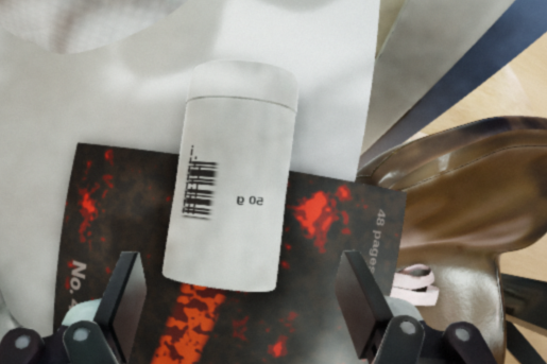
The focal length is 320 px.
> Would you say pixel x=453, y=192 is left or right of the gripper?
Right.
> how far is the white cylindrical container @ x=238, y=184 away from the gripper tips
About 3.3 cm.
> Please report the distance between the fingertips and pixel x=223, y=5.
About 17.1 cm.
